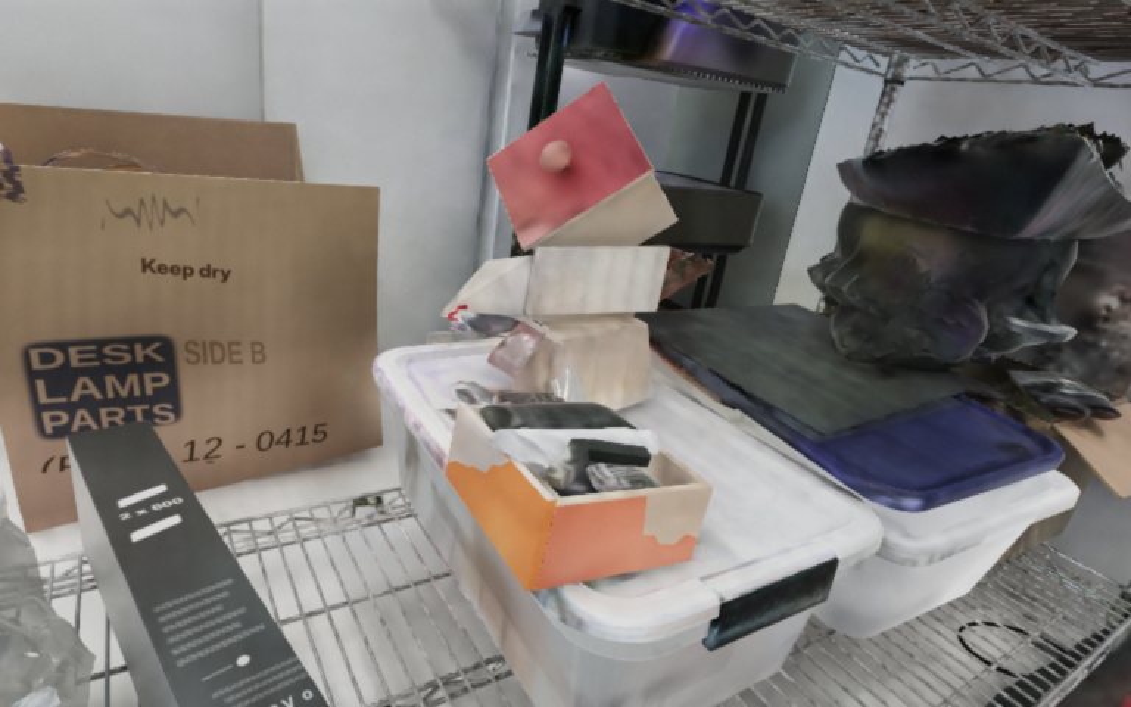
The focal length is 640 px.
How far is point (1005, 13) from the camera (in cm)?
59.9
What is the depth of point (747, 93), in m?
1.245
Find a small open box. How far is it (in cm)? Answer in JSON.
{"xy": [600, 511], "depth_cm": 37.0}
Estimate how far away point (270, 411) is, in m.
0.932
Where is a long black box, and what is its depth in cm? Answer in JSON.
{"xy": [181, 581], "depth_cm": 41.8}
